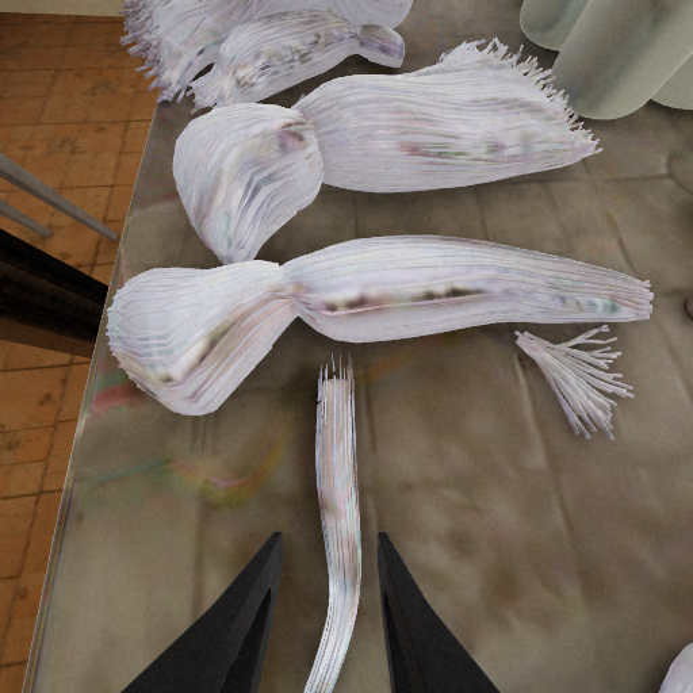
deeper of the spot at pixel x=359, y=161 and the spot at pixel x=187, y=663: spot at pixel x=359, y=161
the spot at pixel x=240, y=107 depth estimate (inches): 4
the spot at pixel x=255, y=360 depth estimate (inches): 4
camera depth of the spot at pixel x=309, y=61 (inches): 7
